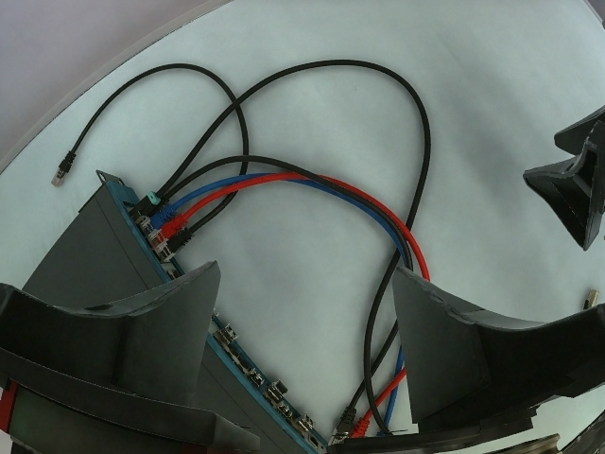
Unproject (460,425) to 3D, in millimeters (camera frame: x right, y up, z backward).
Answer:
(49, -61, -74)

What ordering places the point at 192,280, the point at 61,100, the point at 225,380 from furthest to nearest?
1. the point at 61,100
2. the point at 225,380
3. the point at 192,280

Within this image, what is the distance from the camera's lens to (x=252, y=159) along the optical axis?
26.2 centimetres

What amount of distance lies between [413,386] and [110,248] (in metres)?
0.257

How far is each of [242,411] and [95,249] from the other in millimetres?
193

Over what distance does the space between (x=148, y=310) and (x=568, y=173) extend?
21.6 centimetres

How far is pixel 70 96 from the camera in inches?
12.63

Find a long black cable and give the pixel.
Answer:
(161, 191)

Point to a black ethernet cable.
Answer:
(378, 212)

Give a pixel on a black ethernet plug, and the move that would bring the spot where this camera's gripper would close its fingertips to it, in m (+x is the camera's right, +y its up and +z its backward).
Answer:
(346, 421), offset (0.040, -0.163, -0.106)

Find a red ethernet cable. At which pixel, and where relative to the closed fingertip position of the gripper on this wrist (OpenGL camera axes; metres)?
[272, 178], offset (-0.026, 0.059, -0.116)

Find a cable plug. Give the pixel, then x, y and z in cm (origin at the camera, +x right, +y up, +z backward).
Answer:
(60, 176), at (-28.3, 5.9, -28.4)

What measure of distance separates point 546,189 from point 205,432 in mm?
262

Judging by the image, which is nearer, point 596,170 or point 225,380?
point 596,170

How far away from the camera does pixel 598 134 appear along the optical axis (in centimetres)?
9.7

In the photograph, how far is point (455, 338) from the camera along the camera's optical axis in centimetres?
8.1

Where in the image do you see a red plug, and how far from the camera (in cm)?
(173, 225), 26.3 cm

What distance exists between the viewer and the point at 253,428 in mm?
221

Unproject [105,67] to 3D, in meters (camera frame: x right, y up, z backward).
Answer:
(-0.264, 0.213, -0.319)

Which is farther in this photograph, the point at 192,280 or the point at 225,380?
the point at 225,380

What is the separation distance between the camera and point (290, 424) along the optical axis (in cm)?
23.6

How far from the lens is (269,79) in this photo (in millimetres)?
275

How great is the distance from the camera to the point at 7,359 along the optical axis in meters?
0.026
